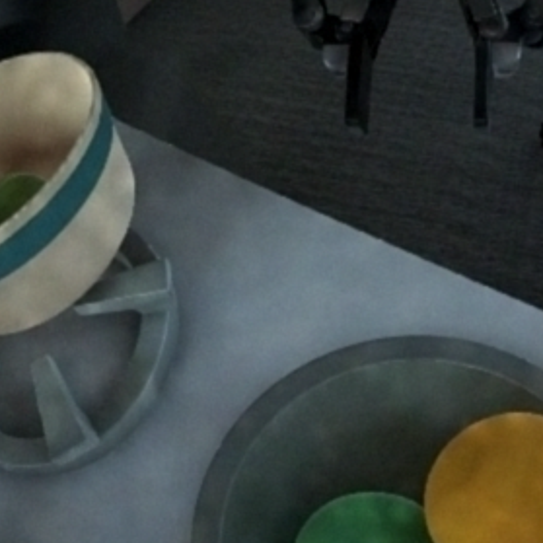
**How far off is the surface at x=516, y=520 from whoever took this picture (m)? Return JSON.**
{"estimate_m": 0.145}

**What depth does the camera see the surface at x=314, y=470 at (m)? Return JSON.**
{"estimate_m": 0.237}

**Let me know the depth of the surface at x=419, y=372. Give it in m. Return JSON.**
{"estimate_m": 0.219}

**At what distance from the camera does the surface at x=341, y=314 appear (m)? Return JSON.**
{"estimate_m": 0.233}

